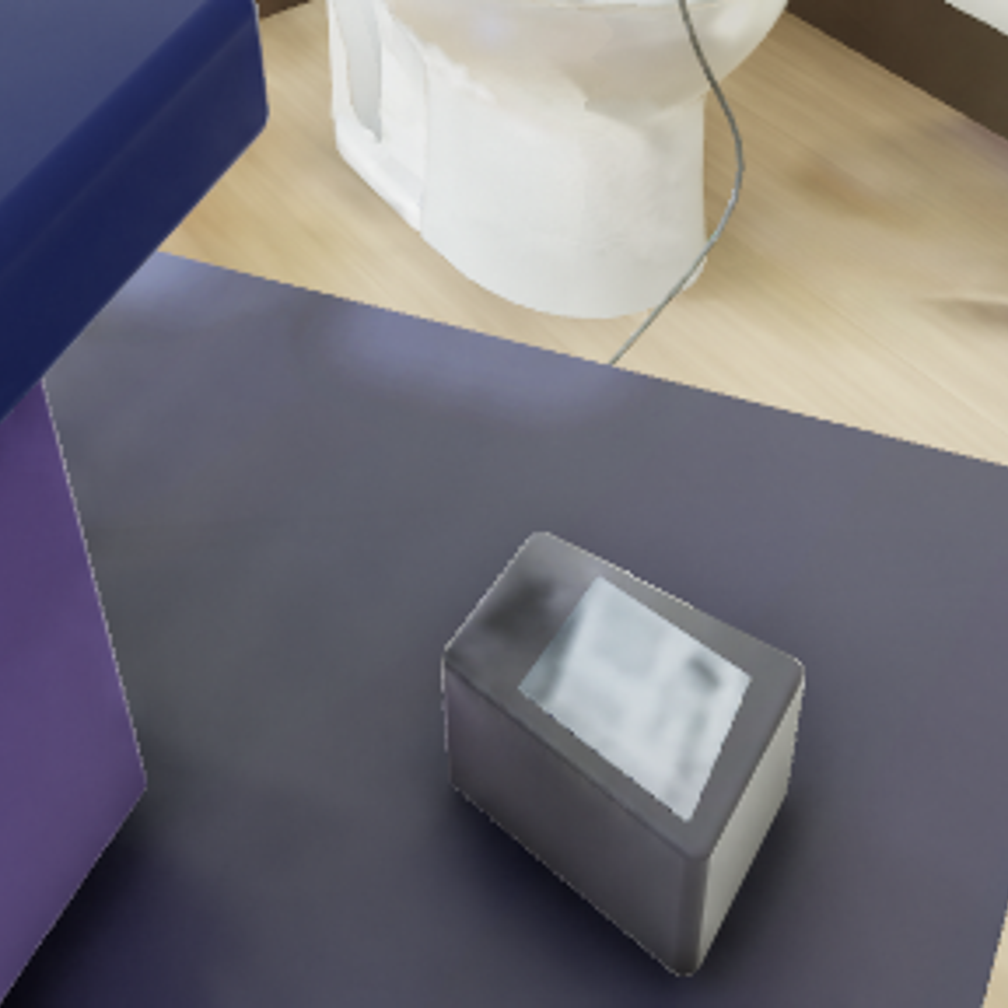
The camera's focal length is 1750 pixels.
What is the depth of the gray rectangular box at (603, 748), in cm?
31.6
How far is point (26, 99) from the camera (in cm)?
24.6
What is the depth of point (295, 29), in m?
1.96
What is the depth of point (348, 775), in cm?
34.4
